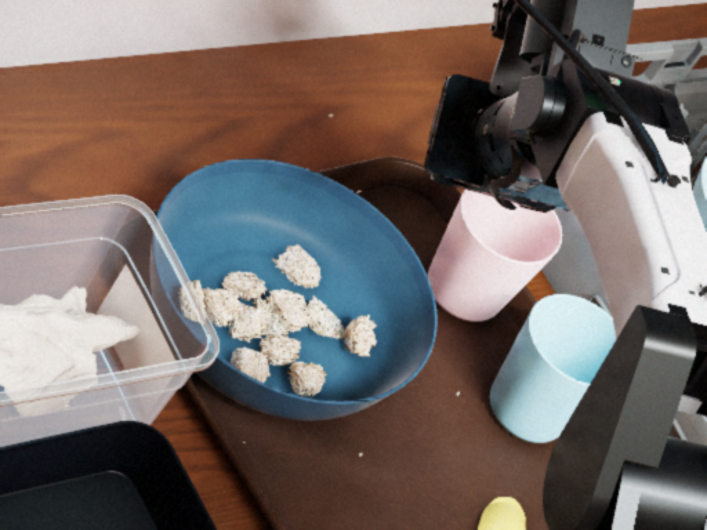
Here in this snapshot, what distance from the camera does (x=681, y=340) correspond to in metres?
1.26

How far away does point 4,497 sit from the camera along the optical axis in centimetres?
152.4

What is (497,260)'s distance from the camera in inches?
67.47

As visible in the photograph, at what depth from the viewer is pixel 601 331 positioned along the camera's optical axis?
67.85 inches

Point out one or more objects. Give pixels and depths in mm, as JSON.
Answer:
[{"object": "white rice", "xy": [278, 355], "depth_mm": 1666}]

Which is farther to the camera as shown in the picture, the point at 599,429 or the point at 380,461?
the point at 380,461

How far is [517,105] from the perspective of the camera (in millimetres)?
1466

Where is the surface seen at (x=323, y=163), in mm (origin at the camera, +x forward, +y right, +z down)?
(1829, -21, -73)

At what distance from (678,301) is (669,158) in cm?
13.6

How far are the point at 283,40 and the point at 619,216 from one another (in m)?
0.58

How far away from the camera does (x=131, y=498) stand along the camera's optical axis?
1.56m

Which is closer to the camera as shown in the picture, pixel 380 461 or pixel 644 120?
pixel 644 120

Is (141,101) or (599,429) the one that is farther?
(141,101)

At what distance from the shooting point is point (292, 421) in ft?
5.43

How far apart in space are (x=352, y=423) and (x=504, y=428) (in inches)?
4.59

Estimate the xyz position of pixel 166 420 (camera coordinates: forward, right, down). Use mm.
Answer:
(1620, -119, 99)

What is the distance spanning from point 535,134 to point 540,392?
284 mm

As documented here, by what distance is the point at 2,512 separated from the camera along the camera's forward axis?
1.52 meters
